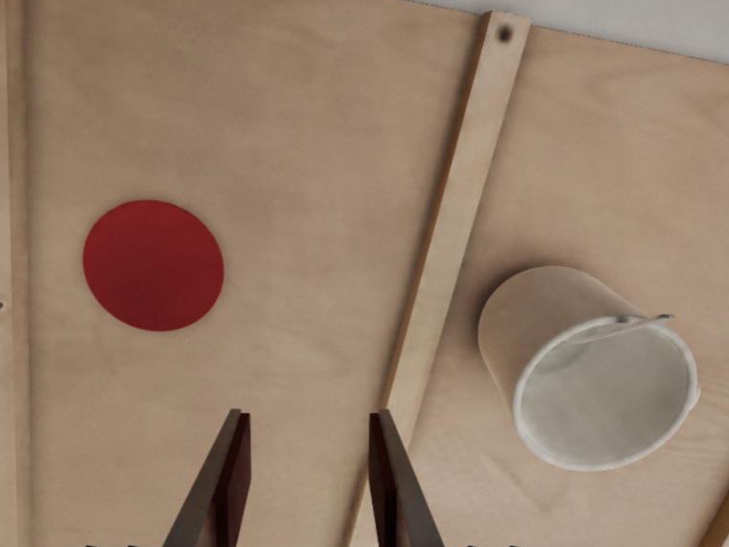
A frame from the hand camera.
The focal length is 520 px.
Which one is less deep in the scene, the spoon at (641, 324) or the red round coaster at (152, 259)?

the spoon

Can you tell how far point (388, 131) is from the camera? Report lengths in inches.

about 11.8 in

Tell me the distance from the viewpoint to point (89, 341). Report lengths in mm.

about 336 mm

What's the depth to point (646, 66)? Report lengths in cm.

about 29.9 cm

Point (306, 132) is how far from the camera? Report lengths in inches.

about 11.7 in

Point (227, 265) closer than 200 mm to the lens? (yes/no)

no

